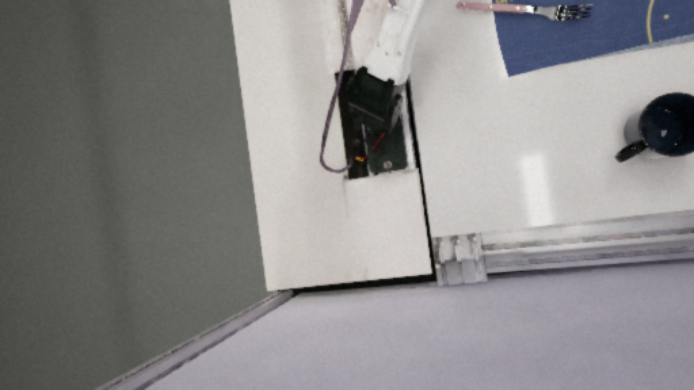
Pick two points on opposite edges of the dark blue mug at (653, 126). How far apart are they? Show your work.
True size ≈ 8.8 cm
Endpoints: (651, 101), (657, 158)
Apparent size = √((657 - 651)² + (158 - 101)²) = 57 px
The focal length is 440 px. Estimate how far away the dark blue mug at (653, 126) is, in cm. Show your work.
Distance = focal length · true size / apparent size = 440 · 8.8 / 57 = 67.9 cm
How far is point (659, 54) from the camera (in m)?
0.704
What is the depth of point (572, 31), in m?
0.736
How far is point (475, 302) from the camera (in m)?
0.662
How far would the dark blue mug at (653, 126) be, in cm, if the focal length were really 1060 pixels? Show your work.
Distance = focal length · true size / apparent size = 1060 · 8.8 / 57 = 163.6 cm
